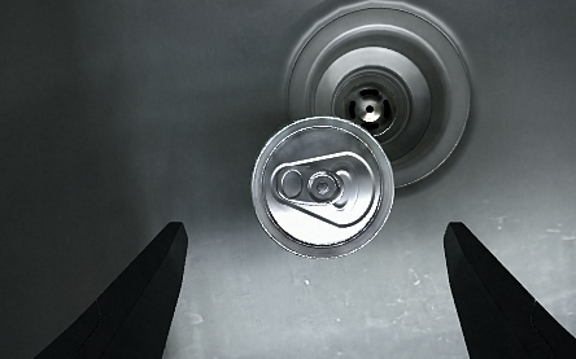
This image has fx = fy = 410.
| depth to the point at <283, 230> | 0.155 m |
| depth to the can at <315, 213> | 0.153 m |
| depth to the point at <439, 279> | 0.250 m |
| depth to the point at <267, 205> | 0.155 m |
